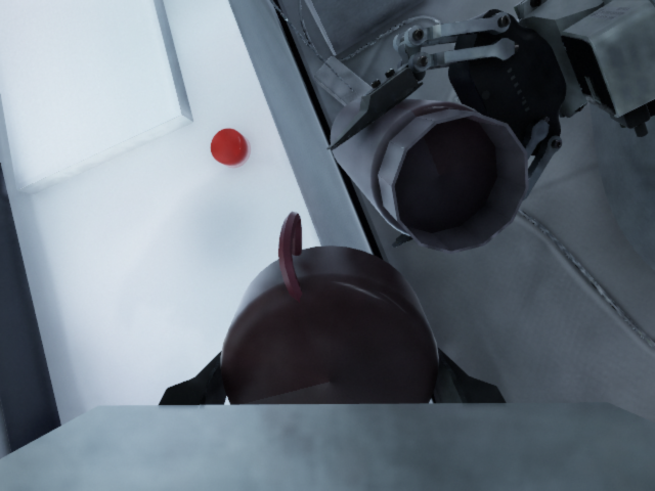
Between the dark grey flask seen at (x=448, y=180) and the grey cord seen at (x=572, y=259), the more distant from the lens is the grey cord.
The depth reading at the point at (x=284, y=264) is 115 mm.
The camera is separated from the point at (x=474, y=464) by 18 mm.
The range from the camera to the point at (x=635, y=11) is 169 mm.
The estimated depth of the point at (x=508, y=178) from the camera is 199 mm.
